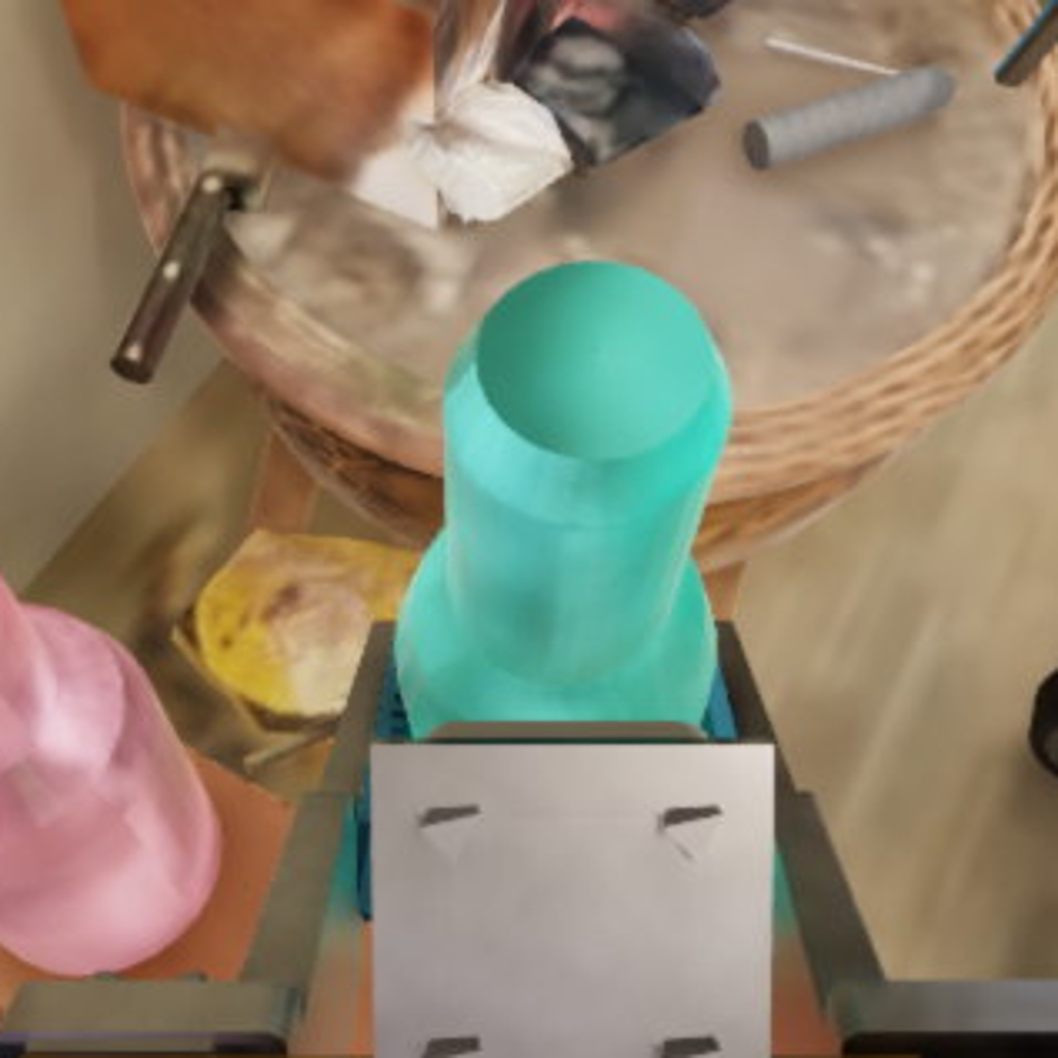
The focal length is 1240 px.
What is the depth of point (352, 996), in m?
0.146
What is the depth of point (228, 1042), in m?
0.107
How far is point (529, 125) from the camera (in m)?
0.567
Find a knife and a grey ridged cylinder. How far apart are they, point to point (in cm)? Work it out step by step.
Knife: at (238, 161), depth ~ 59.4 cm
Grey ridged cylinder: at (809, 138), depth ~ 62.4 cm
Difference across the image ~ 28.2 cm
Depth difference = 62.4 - 59.4 = 3.0 cm
Total distance = sqrt(difference across the image**2 + depth difference**2) = sqrt(28.2**2 + 3.0**2) = 28.4 cm
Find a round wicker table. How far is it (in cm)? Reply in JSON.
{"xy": [852, 418], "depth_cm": 57.1}
